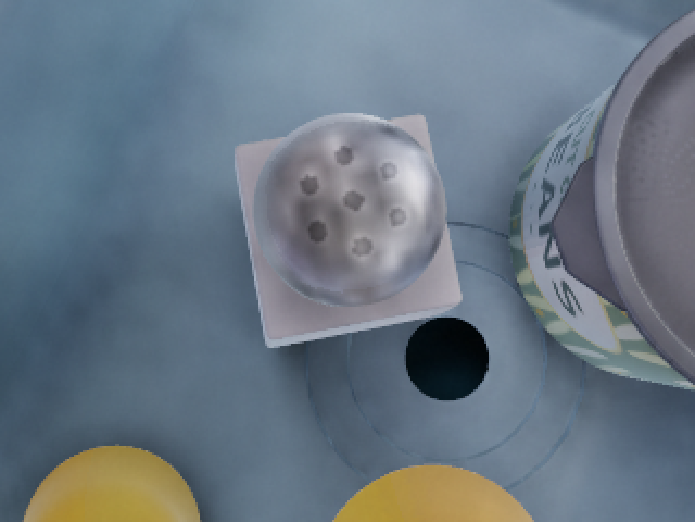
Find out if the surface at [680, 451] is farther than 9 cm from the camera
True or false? true
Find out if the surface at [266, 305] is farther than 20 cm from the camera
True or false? false
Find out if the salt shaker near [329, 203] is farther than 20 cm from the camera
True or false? false
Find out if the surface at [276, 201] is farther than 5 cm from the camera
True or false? true
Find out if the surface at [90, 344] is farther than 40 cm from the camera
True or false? false
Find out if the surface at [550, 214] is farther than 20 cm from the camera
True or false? false
